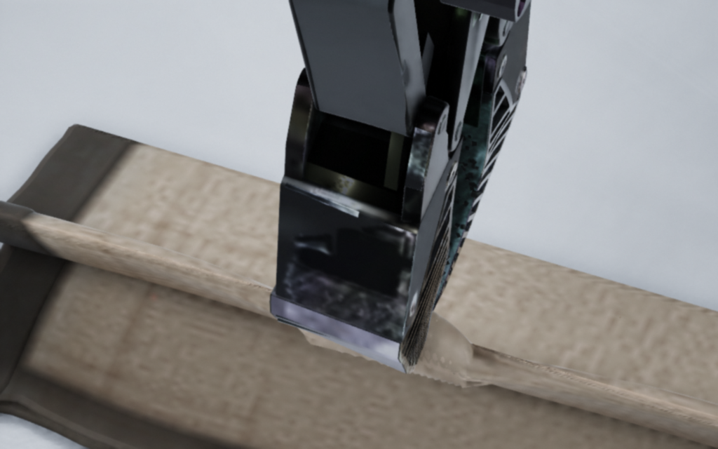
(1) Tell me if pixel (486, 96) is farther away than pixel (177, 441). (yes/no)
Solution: No.
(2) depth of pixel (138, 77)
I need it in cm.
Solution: ~65.7 centimeters.
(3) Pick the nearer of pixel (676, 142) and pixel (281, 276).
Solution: Pixel (281, 276).
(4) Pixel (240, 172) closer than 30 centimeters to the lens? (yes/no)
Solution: No.
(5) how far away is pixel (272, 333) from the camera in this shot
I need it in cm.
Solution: ~59.8 centimeters.
